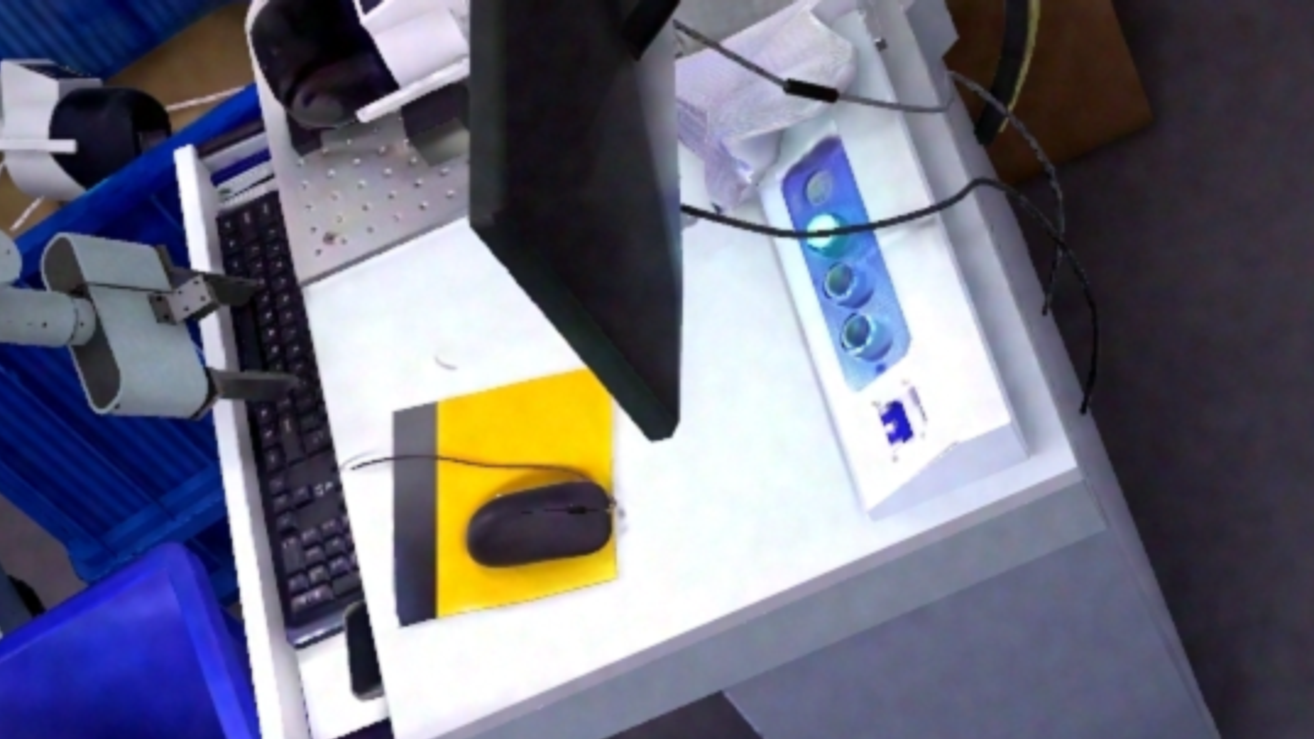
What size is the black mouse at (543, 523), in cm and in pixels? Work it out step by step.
True size: about 11.3 cm
Edges: (465, 535), (611, 513)
Size in pixels = sqrt((611 - 465)^2 + (535 - 513)^2) = 148 px
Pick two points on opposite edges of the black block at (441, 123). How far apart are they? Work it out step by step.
True size: about 5.9 cm
Edges: (427, 93), (457, 156)
Size in pixels = sqrt((457 - 427)^2 + (156 - 93)^2) = 70 px
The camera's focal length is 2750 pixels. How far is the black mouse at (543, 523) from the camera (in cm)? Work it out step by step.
Depth = focal length * true size / size in pixels = 2750 * 11.3 / 148 = 210.0 cm
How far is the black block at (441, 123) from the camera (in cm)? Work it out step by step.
Depth = focal length * true size / size in pixels = 2750 * 5.9 / 70 = 231.8 cm
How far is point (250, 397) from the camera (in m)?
2.237
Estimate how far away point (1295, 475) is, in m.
2.778
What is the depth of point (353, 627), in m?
2.162
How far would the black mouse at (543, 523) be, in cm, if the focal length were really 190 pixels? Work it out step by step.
Depth = focal length * true size / size in pixels = 190 * 11.3 / 148 = 14.5 cm
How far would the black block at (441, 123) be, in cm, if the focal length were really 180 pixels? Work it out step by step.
Depth = focal length * true size / size in pixels = 180 * 5.9 / 70 = 15.2 cm
